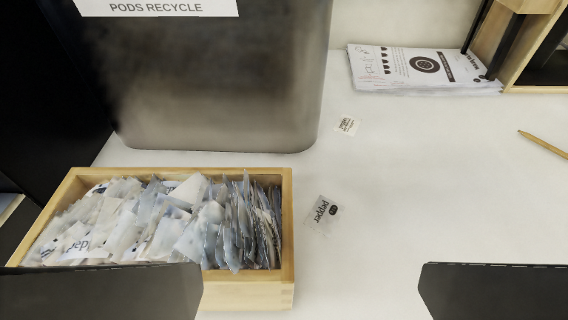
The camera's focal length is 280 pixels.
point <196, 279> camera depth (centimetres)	9
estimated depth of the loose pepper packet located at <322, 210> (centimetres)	26
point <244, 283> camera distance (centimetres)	16
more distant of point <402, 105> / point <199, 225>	point <402, 105>
